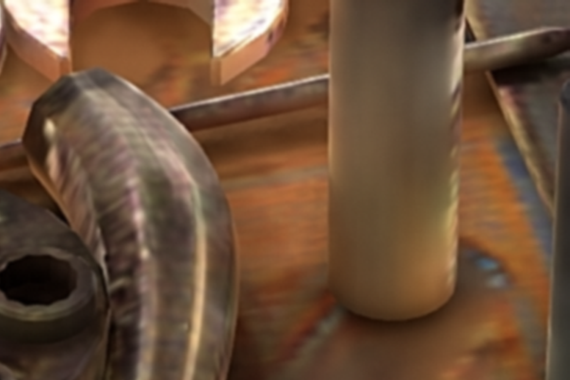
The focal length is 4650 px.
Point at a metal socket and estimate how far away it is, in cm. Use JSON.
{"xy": [390, 74], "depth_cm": 61.9}
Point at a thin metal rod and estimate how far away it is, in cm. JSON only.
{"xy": [190, 114], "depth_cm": 67.5}
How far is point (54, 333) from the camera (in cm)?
61.8
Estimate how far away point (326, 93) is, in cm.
67.8
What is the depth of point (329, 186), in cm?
64.0
